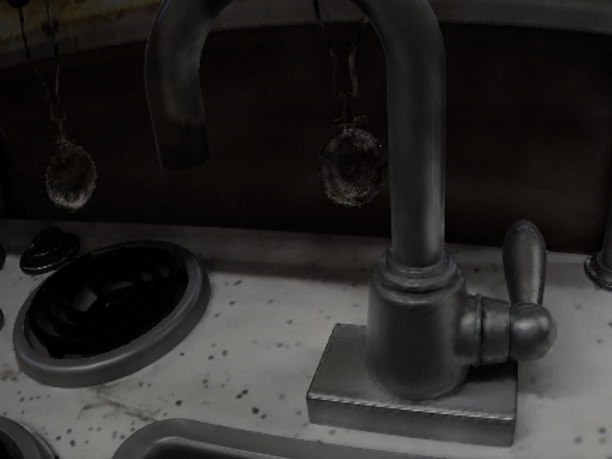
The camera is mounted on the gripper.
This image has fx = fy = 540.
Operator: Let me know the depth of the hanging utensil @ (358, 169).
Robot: I'd say 11.2 inches.
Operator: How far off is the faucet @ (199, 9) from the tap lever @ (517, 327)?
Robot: 6.4 inches or so.
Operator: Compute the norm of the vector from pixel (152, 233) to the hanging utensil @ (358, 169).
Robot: 7.7 inches or so.
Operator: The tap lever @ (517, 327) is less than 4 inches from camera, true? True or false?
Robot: false
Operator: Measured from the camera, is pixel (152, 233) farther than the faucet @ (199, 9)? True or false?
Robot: true
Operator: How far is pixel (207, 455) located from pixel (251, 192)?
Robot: Roughly 7.7 inches.
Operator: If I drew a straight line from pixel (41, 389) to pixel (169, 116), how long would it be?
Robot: It comes to 7.3 inches.
